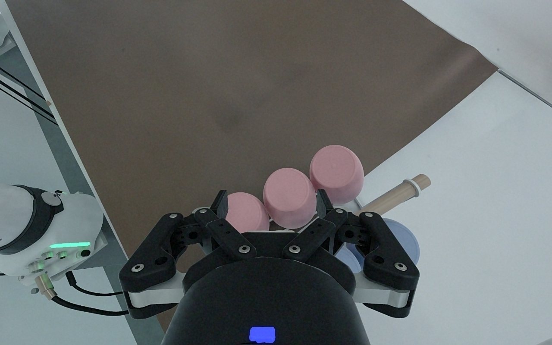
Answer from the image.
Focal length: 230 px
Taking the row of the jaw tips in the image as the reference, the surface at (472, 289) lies below it.
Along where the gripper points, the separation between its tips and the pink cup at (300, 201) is 3.7 cm.
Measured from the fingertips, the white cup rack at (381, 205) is 10.8 cm away.
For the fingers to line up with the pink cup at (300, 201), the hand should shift 3.1 cm to the right.
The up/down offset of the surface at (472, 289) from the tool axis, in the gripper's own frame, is 19.9 cm down.
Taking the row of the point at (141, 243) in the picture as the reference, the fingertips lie above it.
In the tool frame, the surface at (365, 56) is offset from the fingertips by 20.0 cm to the right, 16.3 cm up and 36.0 cm forward.
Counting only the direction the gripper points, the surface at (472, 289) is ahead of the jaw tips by 7.5 cm.
